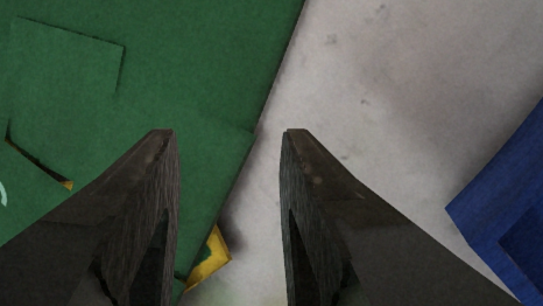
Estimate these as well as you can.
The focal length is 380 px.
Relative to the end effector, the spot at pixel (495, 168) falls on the right.
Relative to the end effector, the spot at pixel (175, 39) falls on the left.
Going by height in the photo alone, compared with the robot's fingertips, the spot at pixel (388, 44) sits higher.
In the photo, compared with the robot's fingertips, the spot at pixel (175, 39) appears higher.
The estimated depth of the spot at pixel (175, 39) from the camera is 171mm.
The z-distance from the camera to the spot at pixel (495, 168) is 132mm.
